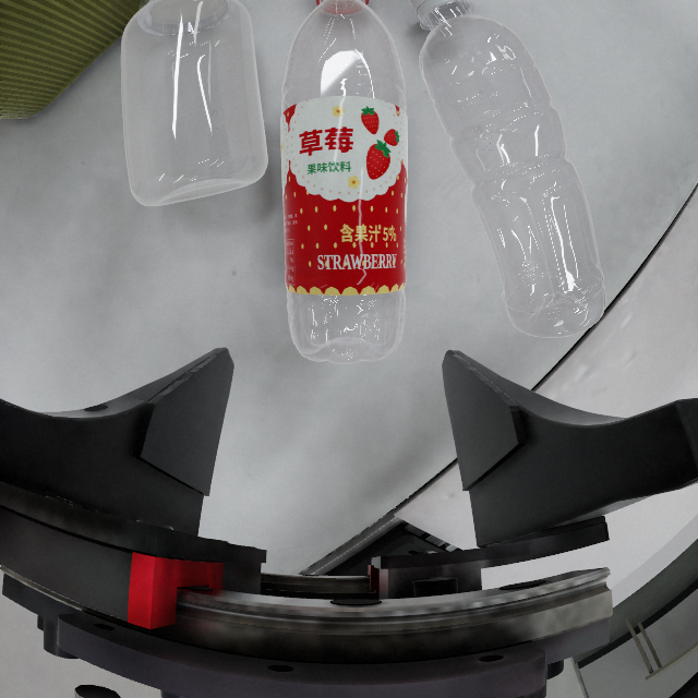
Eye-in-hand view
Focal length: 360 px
[request] Which is farther from the spot the photo was taken from, the point at [540, 357] or the clear plastic bottle at [492, 96]?
[reply] Of the point at [540, 357] and the clear plastic bottle at [492, 96], the one farther from the camera is the point at [540, 357].
[request] Please tell me the depth of the point at [409, 377] as seen from the camera.
[reply] The point at [409, 377] is at a depth of 9.7 inches.
[request] Which one is farther, camera-wise: the point at [648, 184] or the point at [13, 344]?
[reply] As for the point at [648, 184] and the point at [13, 344], the farther away is the point at [13, 344].
[request] Which is farther from the spot the photo was taken from, the point at [256, 528] or the point at [601, 252]?
[reply] In terms of distance to the camera, between the point at [256, 528] and the point at [601, 252] the larger belongs to the point at [256, 528].
